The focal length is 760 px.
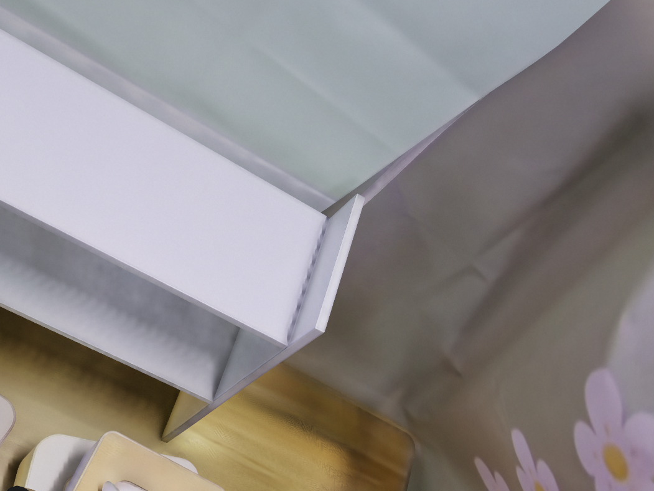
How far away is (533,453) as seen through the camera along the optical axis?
71.2 centimetres

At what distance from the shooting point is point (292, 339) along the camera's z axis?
25.69 inches

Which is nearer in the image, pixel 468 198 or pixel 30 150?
pixel 30 150

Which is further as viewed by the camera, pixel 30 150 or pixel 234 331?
pixel 234 331

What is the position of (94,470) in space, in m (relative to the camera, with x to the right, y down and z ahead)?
(-0.216, 0.209, 0.702)

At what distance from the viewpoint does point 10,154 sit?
1.968 ft

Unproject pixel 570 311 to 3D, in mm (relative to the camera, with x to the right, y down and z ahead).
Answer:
(213, 58, 671)

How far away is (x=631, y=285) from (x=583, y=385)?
3.45 inches

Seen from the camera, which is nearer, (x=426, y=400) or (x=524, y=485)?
(x=524, y=485)

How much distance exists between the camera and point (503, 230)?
0.765m

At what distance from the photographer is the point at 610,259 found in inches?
25.23

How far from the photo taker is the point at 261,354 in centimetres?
71.2

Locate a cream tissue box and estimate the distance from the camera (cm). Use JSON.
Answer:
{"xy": [23, 476], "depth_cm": 76.9}

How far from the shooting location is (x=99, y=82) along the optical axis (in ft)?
2.331

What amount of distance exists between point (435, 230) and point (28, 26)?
0.447 meters

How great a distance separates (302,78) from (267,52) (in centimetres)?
3.7

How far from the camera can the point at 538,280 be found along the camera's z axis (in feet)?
2.433

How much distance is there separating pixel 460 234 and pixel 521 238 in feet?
0.238
